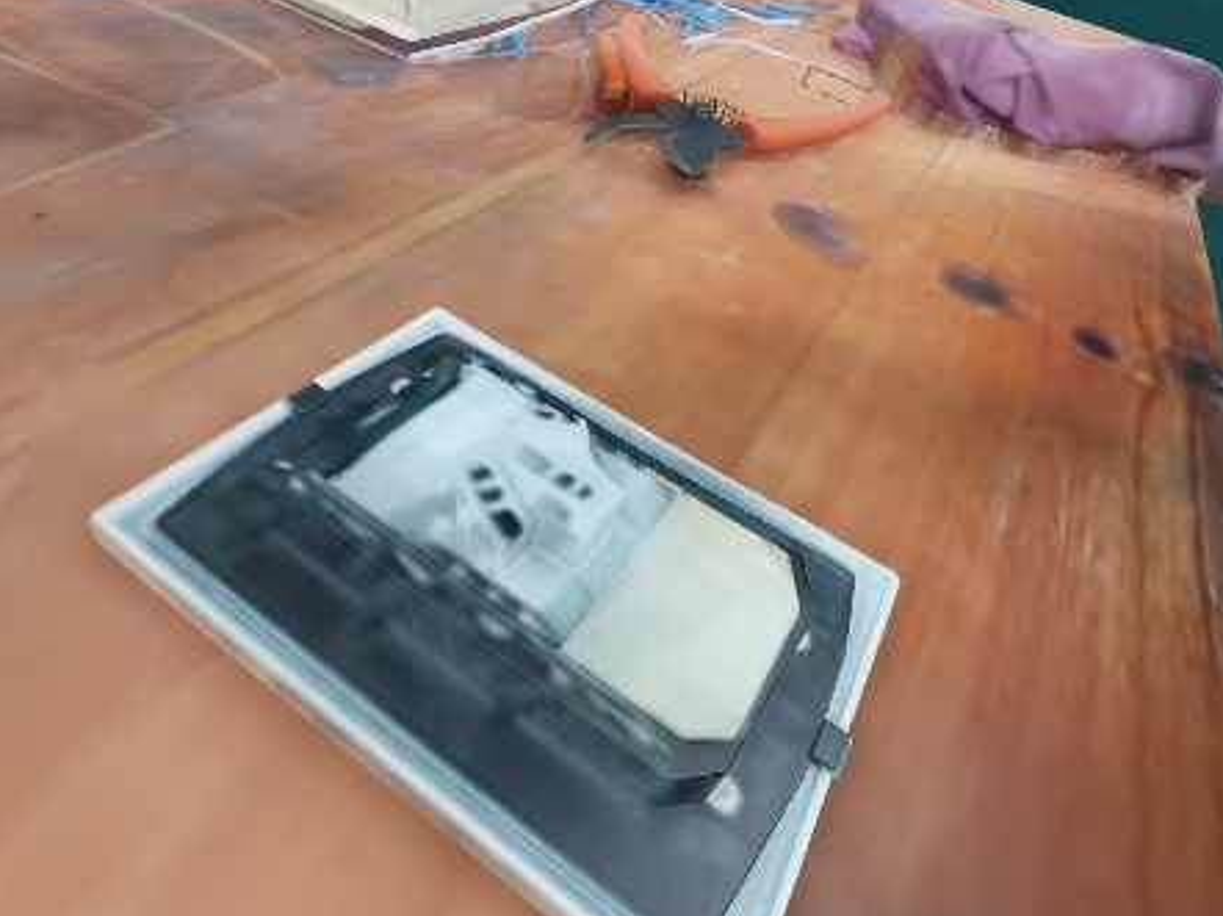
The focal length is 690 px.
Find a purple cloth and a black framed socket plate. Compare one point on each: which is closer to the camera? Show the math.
Purple cloth: pixel (1144, 123), depth ≈ 35.3 cm
Black framed socket plate: pixel (504, 643), depth ≈ 9.9 cm
Depths: 9.9 < 35.3
Closer to the camera: black framed socket plate
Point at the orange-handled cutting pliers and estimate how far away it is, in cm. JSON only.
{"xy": [687, 145], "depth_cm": 25.9}
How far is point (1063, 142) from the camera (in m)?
0.351
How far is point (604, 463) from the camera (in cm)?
12.4
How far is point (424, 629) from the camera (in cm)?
10.8
